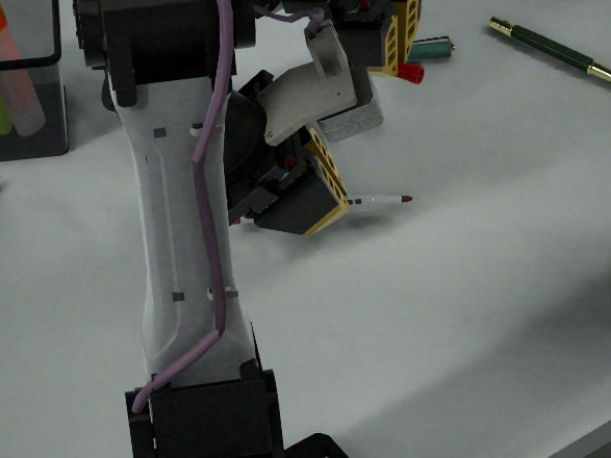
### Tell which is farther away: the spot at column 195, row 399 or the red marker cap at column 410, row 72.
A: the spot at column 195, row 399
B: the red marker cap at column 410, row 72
B

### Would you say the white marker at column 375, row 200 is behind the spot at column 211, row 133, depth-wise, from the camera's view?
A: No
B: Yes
B

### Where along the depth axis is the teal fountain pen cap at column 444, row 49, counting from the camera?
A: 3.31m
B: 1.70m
B

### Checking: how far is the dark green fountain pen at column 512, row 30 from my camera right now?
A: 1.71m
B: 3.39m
A

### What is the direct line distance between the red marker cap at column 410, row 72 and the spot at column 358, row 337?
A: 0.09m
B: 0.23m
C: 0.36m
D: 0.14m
B

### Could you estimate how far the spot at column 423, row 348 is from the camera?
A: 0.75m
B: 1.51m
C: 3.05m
B

